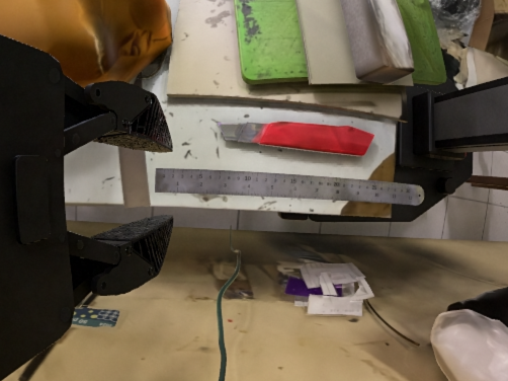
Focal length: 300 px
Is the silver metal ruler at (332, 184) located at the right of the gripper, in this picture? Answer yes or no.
Yes

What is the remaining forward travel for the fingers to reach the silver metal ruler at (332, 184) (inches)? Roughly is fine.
6 inches

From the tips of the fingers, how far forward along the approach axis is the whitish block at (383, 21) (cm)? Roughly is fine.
8 centimetres

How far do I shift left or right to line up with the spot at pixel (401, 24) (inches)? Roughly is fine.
Right 8 inches

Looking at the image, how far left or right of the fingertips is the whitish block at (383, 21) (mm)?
Right 172 millimetres

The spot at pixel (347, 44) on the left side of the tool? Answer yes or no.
No

